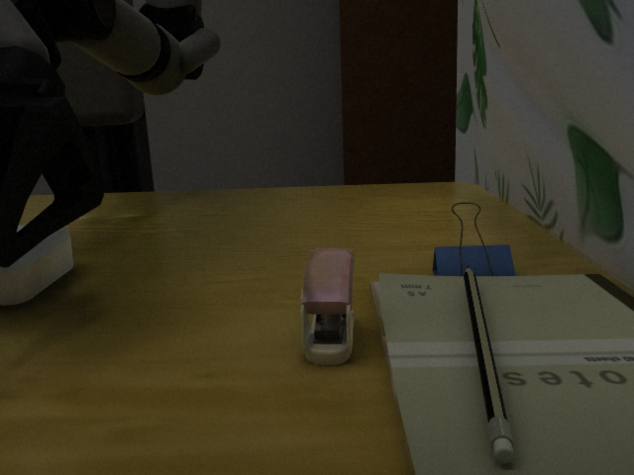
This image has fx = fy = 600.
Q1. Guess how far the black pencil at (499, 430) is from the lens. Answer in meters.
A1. 0.216 metres.

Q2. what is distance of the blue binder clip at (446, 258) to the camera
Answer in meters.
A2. 0.412 metres.

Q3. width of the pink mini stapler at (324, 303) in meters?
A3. 0.026 metres.

